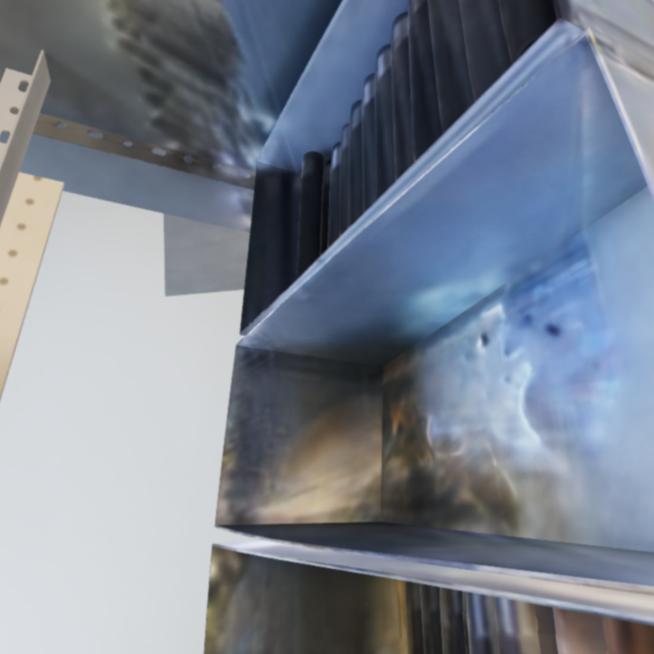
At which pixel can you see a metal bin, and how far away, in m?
(651, 252), 0.159 m

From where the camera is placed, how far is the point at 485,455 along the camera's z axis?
0.755ft

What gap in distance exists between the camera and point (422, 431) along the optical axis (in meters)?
0.298

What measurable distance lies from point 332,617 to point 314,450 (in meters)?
0.114

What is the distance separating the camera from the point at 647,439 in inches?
5.84

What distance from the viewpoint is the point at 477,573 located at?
0.131 meters

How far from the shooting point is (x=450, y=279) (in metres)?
0.239

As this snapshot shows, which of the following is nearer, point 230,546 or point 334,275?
point 334,275

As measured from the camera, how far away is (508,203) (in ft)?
0.592

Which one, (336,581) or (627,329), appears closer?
(627,329)

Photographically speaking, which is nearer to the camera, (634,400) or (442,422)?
(634,400)

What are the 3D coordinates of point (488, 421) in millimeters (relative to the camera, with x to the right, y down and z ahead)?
(87, 51, 232)

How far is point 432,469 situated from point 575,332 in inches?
5.25

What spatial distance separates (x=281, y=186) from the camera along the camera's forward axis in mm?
409

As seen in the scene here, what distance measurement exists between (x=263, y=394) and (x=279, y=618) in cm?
15.2

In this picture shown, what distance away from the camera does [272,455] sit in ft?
1.082

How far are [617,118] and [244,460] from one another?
0.951 ft

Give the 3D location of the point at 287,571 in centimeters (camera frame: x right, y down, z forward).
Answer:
(-2.7, 17.0, 30.2)
